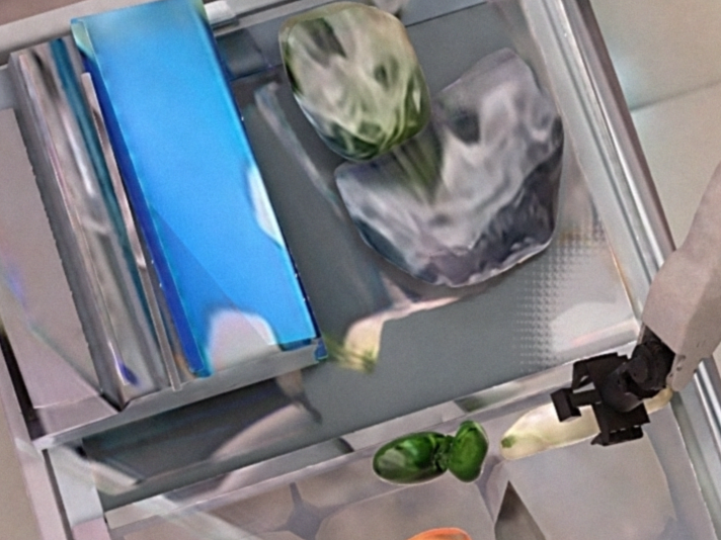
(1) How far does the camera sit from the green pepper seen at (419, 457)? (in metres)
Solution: around 4.33 meters
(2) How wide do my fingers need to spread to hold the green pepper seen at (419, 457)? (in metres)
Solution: around 0.08 meters
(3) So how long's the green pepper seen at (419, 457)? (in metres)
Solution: around 0.11 meters
